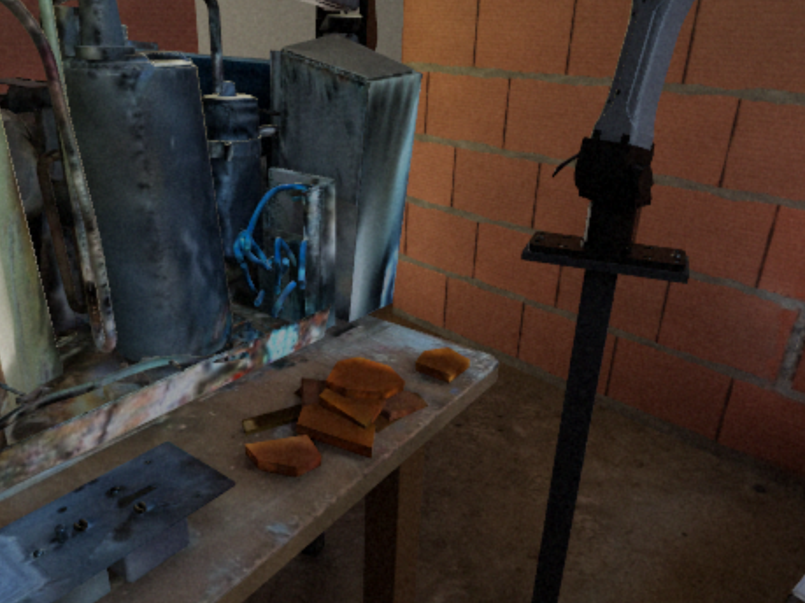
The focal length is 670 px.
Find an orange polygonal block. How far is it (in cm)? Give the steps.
Position in the image: (430, 365)
Edge pixels: (421, 355), (464, 371)
Size in the image = sqrt((464 - 421)^2 + (371 - 355)^2) = 46 px
Physical size: about 4.3 cm
Depth = focal length * physical size / size in the image = 670 * 4.3 / 46 = 62.6 cm
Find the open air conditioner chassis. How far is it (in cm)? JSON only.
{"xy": [120, 383], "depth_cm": 54.8}
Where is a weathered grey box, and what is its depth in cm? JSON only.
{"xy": [376, 95], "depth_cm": 57.5}
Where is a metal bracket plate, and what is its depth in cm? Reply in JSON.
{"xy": [113, 510], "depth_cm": 38.4}
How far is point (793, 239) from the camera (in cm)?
141.5
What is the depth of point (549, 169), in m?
1.793
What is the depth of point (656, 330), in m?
1.695
